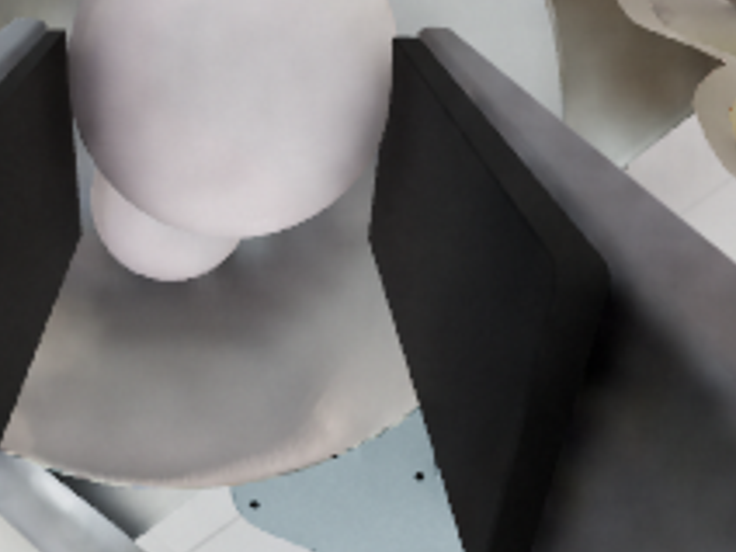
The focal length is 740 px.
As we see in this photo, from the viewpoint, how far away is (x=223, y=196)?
0.079 m

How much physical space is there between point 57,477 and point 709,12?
0.834 ft

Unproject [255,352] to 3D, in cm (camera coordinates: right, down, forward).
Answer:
(-3.8, 2.3, 23.1)

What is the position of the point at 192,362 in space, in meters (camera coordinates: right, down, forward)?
(-0.057, 0.027, 0.229)

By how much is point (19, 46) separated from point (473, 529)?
0.202ft

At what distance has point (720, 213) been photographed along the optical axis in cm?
125.8

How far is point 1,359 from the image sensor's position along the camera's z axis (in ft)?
0.203

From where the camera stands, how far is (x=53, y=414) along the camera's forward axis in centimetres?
19.9

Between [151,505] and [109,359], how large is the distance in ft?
0.290

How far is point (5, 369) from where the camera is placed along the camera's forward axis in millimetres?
63

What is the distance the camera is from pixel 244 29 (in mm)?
71

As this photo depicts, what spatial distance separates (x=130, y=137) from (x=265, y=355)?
0.160 m

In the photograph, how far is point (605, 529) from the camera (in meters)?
0.047

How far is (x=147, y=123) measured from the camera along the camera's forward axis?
0.073 metres

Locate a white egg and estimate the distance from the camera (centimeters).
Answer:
(241, 39), 7.1 centimeters
